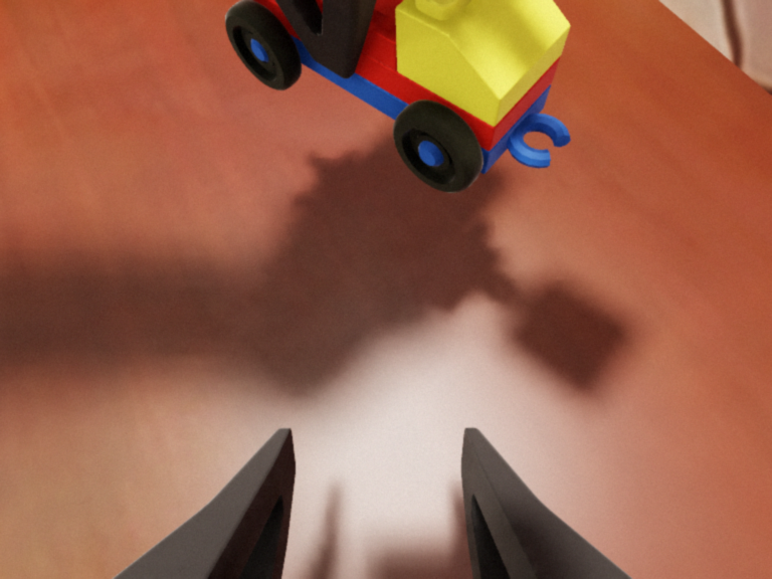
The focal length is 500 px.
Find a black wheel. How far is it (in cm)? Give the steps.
Location: (454, 129)
Opposite edges: (402, 110), (473, 181)
Size in pixels = √((473 − 402)² + (181 − 110)²) = 100 px
Real size ≈ 2.7 cm
Depth = focal length × real size / size in pixels = 500 × 2.7 / 100 = 13.5 cm
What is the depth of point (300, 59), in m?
0.158
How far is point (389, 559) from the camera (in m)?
0.185
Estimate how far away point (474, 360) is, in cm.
21.4
